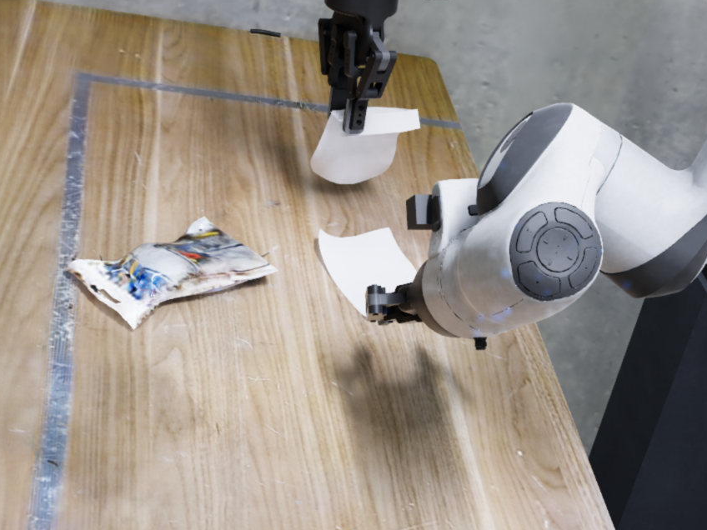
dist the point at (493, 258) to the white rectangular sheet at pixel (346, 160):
56 centimeters
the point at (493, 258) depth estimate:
103 centimeters
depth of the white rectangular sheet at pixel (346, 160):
157 centimeters
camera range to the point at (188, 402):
124 centimeters
